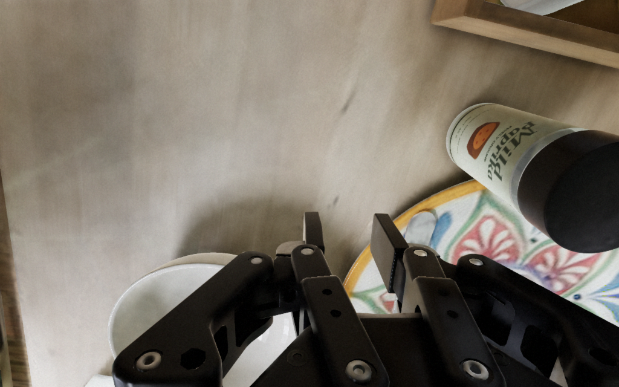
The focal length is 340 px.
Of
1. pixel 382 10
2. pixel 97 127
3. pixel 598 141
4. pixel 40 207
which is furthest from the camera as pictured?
pixel 40 207

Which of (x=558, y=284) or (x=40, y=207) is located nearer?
(x=40, y=207)

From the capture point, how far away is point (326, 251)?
0.27 metres

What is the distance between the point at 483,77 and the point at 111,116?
9.77 inches

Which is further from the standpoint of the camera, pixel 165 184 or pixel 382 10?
pixel 165 184

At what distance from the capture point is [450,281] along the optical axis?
103 millimetres

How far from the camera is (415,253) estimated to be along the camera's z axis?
12.7cm

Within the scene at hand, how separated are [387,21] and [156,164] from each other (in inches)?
7.18

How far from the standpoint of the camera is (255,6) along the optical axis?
0.20 m

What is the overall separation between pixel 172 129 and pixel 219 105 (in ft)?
0.12

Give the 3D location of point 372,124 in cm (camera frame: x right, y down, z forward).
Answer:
(4.3, -4.7, 23.3)

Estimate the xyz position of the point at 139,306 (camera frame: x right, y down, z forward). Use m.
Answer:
(-0.127, 0.085, 0.255)

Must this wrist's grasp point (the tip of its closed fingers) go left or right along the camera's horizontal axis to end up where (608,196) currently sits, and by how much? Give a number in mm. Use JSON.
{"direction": "right", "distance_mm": 99}

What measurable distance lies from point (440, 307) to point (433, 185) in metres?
0.17

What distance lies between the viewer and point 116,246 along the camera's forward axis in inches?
10.63

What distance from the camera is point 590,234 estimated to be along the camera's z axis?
0.14m

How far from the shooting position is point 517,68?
0.719 feet

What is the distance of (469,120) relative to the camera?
211 mm

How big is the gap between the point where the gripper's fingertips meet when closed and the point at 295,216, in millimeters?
92

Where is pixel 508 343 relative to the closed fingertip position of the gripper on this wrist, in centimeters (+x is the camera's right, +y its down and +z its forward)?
(4.8, 3.0, -6.1)

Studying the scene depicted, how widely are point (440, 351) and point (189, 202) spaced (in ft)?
0.71

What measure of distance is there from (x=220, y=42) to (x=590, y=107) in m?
0.25

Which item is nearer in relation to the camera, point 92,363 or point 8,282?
point 92,363

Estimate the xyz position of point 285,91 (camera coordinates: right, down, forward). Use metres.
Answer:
(-0.016, -0.067, 0.224)

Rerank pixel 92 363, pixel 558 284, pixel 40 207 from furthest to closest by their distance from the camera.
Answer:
pixel 92 363 > pixel 558 284 > pixel 40 207

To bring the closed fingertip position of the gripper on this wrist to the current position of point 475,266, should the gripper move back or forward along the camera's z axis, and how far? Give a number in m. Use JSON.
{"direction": "back", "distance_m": 0.052}

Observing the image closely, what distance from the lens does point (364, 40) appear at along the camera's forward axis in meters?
0.21
